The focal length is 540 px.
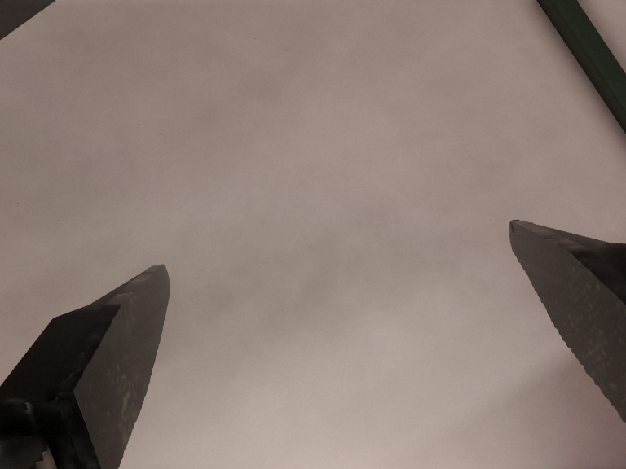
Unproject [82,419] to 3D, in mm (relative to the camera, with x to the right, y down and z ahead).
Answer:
(-35, 28, 81)

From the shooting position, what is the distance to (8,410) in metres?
0.08

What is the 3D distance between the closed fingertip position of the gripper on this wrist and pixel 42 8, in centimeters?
14.2

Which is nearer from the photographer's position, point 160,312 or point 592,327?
point 592,327

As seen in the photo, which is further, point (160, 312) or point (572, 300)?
point (160, 312)

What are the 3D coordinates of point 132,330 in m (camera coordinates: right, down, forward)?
(-0.036, 0.019, 0.106)

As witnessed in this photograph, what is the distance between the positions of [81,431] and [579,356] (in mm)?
87

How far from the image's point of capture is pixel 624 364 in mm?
86

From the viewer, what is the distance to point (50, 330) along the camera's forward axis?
3.85 inches

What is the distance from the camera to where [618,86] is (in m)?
0.18

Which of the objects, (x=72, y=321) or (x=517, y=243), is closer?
(x=72, y=321)

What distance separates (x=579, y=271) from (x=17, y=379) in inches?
3.78

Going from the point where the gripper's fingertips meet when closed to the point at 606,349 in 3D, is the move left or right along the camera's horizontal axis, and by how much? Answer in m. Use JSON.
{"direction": "right", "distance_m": 0.043}

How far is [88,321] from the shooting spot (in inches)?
3.92

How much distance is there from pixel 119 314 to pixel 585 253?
8.6 centimetres

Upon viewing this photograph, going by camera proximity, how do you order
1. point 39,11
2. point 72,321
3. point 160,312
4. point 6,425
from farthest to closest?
point 39,11 → point 160,312 → point 72,321 → point 6,425

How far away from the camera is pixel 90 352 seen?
88 millimetres

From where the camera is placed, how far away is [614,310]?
0.09 meters

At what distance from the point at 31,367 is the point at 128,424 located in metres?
0.02

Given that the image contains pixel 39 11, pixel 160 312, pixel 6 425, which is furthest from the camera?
pixel 39 11

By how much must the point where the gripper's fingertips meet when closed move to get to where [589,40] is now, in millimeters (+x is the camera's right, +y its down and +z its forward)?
(85, -66, 39)

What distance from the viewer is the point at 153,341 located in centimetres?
11.8

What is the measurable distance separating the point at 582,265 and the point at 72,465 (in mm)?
91

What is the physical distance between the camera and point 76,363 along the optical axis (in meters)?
0.09

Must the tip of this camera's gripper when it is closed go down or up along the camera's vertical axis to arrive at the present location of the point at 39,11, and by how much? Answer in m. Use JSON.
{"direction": "up", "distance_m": 0.083}

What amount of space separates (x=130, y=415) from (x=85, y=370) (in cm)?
2.0

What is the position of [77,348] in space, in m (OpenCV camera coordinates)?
(-0.040, 0.019, 0.090)
